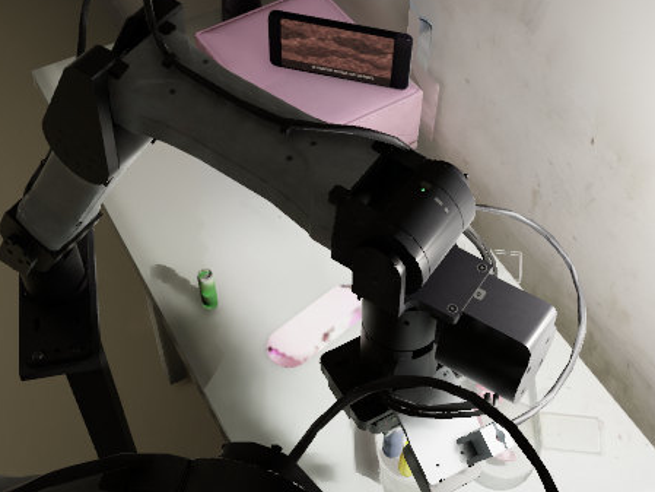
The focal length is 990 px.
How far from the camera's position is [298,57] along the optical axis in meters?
1.118

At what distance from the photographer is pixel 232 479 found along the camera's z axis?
333 millimetres

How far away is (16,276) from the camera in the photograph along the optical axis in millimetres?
2050

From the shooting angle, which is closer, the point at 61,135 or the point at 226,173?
the point at 226,173

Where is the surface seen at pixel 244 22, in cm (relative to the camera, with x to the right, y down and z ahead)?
(-10.0, -26.8, 118.6)

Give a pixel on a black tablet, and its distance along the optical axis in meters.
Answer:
[317, 45], 1.097 meters

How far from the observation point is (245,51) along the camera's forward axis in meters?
1.153

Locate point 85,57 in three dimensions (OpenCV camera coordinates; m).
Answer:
(-0.156, -0.121, 0.635)

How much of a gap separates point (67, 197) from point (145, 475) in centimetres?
51.9

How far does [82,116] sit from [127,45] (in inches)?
3.29

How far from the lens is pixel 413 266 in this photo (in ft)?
1.899

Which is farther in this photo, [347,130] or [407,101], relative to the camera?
[407,101]

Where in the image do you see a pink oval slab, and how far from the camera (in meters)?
(327,323), 1.036 meters

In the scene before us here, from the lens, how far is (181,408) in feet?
6.114

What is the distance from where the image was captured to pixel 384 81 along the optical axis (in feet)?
3.650

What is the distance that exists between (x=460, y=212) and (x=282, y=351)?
451 millimetres

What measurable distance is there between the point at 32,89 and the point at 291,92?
1.463 meters

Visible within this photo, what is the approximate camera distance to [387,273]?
58.9 cm

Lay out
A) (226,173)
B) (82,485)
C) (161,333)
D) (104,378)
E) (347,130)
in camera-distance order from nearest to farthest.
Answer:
(82,485), (347,130), (226,173), (104,378), (161,333)
